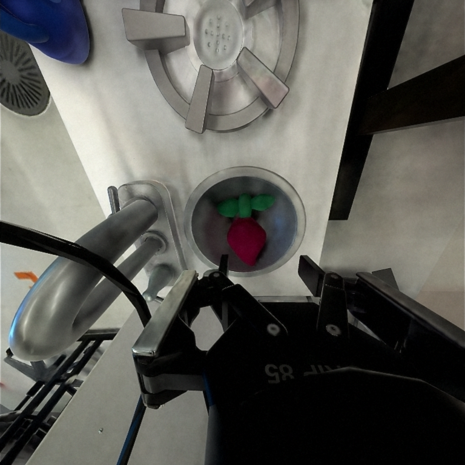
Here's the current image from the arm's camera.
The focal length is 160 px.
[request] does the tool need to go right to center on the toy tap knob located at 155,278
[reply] Nope.
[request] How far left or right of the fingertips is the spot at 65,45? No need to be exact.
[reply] It's 16 centimetres left.
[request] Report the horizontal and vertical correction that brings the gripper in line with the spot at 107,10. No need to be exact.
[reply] You'd go 14 centimetres left and 22 centimetres up.
